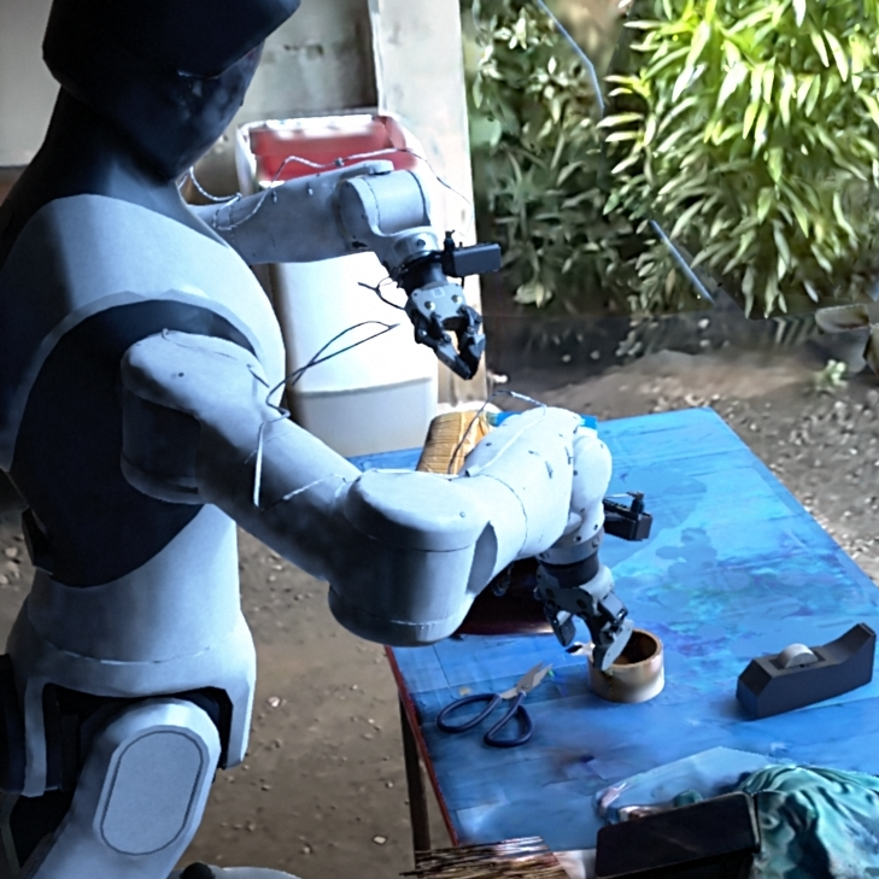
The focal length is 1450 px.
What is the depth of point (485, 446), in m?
1.24
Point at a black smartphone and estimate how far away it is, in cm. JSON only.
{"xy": [650, 839], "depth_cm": 135.6}
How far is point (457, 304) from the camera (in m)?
1.82
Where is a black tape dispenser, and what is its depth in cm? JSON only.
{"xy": [766, 678], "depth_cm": 157.1}
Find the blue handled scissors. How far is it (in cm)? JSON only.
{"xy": [529, 678], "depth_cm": 164.4}
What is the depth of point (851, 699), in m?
1.61
